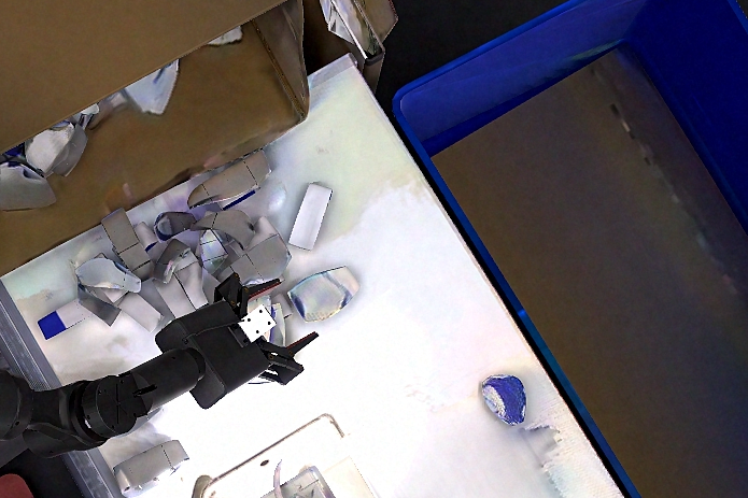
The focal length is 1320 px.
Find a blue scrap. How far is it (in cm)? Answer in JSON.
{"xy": [508, 398], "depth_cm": 165.8}
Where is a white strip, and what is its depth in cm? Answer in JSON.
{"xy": [307, 223], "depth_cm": 168.1}
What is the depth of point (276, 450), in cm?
164.9
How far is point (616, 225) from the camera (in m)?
2.02
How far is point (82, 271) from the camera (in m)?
1.65
